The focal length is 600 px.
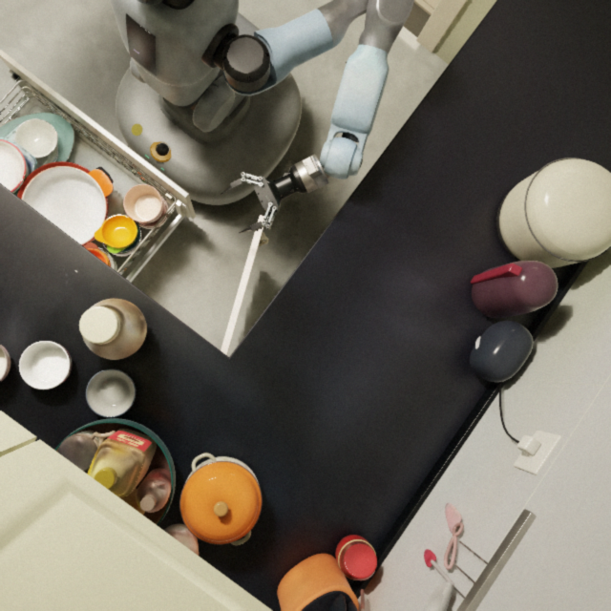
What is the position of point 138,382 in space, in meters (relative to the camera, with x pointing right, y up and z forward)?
(-0.384, -0.177, 1.383)

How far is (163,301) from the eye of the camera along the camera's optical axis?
2.147 m

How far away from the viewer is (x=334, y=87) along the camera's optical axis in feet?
7.557

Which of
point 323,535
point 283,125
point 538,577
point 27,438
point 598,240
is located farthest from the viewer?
point 283,125

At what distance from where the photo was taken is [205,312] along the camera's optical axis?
216.3 centimetres

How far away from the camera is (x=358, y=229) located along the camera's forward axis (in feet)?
4.854

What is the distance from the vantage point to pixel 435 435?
4.794 ft

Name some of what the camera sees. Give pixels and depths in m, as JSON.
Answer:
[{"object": "white bowl", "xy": [35, 369], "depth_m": 1.348}]

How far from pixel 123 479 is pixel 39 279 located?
21.45 inches

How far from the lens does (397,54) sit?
234.9cm

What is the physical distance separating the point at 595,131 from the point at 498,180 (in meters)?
0.308

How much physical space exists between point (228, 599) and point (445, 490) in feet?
2.707

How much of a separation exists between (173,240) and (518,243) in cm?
123.6

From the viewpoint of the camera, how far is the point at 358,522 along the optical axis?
1.420m

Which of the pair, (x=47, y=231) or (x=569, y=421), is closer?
(x=569, y=421)

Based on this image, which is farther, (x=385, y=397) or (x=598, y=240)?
(x=385, y=397)

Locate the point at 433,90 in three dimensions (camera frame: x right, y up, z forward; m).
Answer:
(0.328, 0.551, 1.536)

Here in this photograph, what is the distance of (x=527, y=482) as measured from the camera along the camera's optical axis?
1.085m
